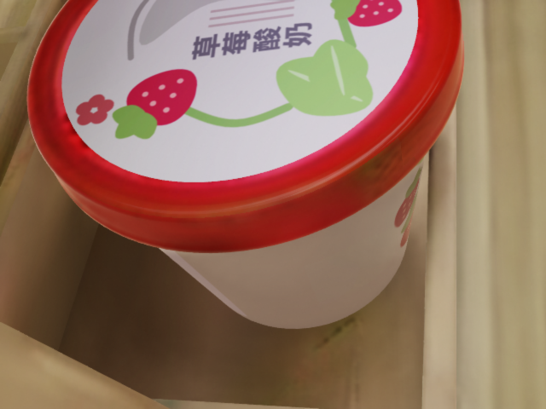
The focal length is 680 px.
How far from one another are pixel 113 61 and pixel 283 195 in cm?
6.0

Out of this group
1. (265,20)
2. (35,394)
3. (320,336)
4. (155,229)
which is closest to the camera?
(35,394)

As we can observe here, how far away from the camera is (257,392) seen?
0.660 ft

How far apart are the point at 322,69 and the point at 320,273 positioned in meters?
0.051

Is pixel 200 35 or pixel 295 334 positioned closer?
pixel 200 35

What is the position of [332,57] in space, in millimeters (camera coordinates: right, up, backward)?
(13, 31, -144)

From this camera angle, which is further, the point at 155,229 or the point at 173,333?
the point at 173,333

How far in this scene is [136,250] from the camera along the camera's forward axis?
239 mm

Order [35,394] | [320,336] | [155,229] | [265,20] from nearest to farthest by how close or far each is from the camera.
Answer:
[35,394] < [155,229] < [265,20] < [320,336]

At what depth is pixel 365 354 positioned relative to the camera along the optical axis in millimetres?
200

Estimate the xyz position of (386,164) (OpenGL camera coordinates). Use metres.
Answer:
(0.022, 0.008, -0.130)

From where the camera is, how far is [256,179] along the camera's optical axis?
131mm

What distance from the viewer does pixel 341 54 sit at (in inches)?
5.68

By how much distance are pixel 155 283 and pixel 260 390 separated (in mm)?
54

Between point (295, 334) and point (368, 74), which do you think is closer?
point (368, 74)

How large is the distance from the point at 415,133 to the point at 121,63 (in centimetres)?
7.0

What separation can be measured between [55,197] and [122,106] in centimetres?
8.5

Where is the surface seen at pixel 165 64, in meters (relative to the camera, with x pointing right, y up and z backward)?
(-0.024, 0.032, -0.154)

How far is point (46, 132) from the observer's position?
0.150m

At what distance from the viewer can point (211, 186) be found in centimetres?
13.2

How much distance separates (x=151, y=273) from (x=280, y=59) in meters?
0.110

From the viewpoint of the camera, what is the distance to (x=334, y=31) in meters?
0.148

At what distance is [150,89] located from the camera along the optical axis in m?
0.151
